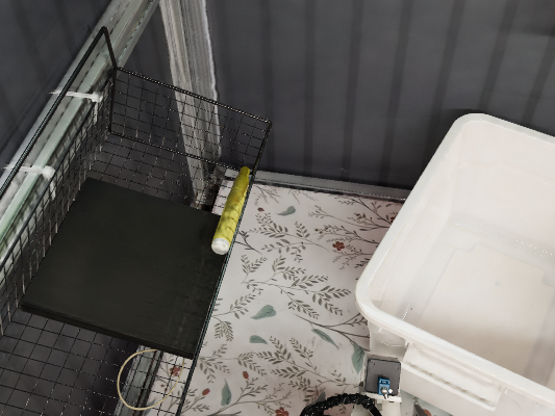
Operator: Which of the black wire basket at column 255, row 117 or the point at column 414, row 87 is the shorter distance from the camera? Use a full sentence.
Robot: Looking at the black wire basket at column 255, row 117 and the point at column 414, row 87, what sits nearer the lens is the black wire basket at column 255, row 117.
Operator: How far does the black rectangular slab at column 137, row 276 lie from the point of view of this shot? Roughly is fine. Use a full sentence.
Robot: From the viewpoint of this photo, the black rectangular slab at column 137, row 276 is 57 cm away.
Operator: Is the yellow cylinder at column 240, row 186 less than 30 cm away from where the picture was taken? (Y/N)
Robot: N
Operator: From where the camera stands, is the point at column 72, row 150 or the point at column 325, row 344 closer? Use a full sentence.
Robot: Checking the point at column 72, row 150 against the point at column 325, row 344, the one with less depth is the point at column 72, row 150.
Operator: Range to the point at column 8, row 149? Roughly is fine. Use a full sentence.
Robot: Along the camera's viewing axis, the point at column 8, row 149 is 53 cm out.
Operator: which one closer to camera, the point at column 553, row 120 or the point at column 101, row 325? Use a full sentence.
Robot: Comparing how far the point at column 553, row 120 and the point at column 101, row 325 are from the camera, the nearer is the point at column 101, row 325.
